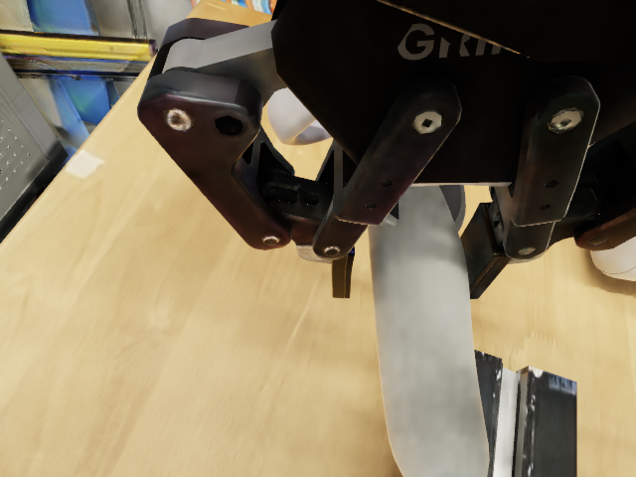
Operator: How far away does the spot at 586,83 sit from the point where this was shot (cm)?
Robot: Approximately 7.3 cm.
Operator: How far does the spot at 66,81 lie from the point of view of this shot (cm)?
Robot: Depth: 115.6 cm.
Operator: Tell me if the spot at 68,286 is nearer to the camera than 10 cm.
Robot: no
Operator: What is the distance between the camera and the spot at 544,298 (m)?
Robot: It's roughly 0.315 m from the lens.
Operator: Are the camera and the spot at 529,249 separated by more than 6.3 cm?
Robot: yes
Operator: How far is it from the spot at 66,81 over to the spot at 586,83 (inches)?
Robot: I get 54.4 in.
